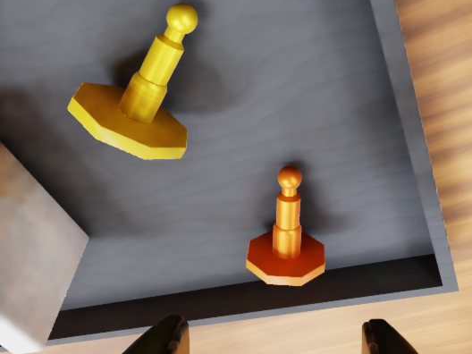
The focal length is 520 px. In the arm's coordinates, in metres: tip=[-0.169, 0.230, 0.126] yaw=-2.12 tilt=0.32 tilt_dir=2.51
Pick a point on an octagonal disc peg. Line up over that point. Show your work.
Octagonal disc peg: at (138, 135)
Where the gripper would land: (284, 183)
Error right in the image: about -0.028 m
Error up in the image: about 0.026 m
Image right, in the arm's axes = (cos(yaw), sin(yaw)) = (cos(-2.12), sin(-2.12)) = (-0.522, -0.853)
Image up, in the arm's axes = (-sin(yaw), cos(yaw)) = (0.853, -0.522)
Move = error right * image right + error up * image up = -0.028 * (-0.522, -0.853) + 0.026 * (0.853, -0.522) = (0.037, 0.010) m
Goal = tip + move = (-0.169, 0.230) + (0.037, 0.010) = (-0.132, 0.240) m
Distance to move = sqrt(0.037^2 + 0.010^2) = 0.038 m
Lined up before moving (within 0.02 m)? 0.038 >= 0.02, so no
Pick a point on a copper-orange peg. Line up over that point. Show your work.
Copper-orange peg: at (281, 265)
Where the gripper would land: (284, 183)
Error right in the image: about -0.001 m
Error up in the image: about -0.020 m
Image right, in the arm's axes = (cos(yaw), sin(yaw)) = (cos(-2.12), sin(-2.12)) = (-0.522, -0.853)
Image up, in the arm's axes = (-sin(yaw), cos(yaw)) = (0.853, -0.522)
Move = error right * image right + error up * image up = -0.001 * (-0.522, -0.853) + (-0.020) * (0.853, -0.522) = (-0.017, 0.011) m
Goal = tip + move = (-0.169, 0.230) + (-0.017, 0.011) = (-0.186, 0.241) m
Distance to move = sqrt((-0.017)^2 + 0.011^2) = 0.02025 m
Lined up before moving (within 0.02 m)? 0.02025 >= 0.02, so no
